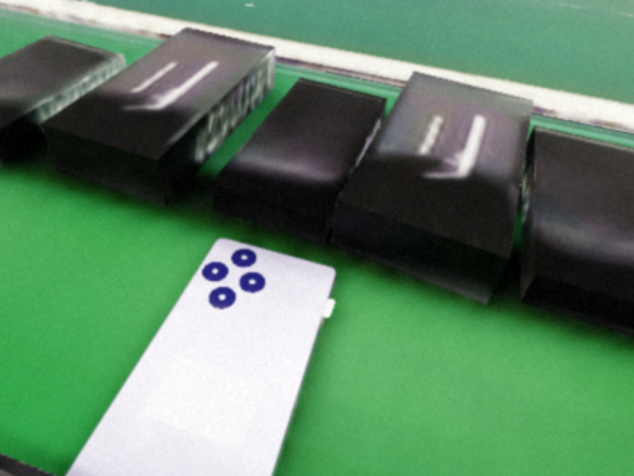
Tell me the distance from the viewpoint to the spot at <157, 84>. (in mm) Answer in a sentence.
The spot at <157, 84> is at a depth of 341mm.
Please verify whether the lens is less than 100mm from the spot at <501, 173>.
no
I want to know how far the black box at <590, 261> is from the camera. (in mm) Answer in a sentence.
Relative to the camera, the black box at <590, 261> sits at a depth of 276mm.
How do the spot at <623, 305> and the spot at <202, 163> compare, which is closer to the camera? Answer in a sentence.
Out of the spot at <623, 305> and the spot at <202, 163>, closest to the camera is the spot at <623, 305>.
I need to know: is the spot at <318, 188> over 630mm from the camera?
no
Depth of the spot at <230, 292> from the viewer? (in mm) Answer in a sentence.
The spot at <230, 292> appears at a camera distance of 260mm.
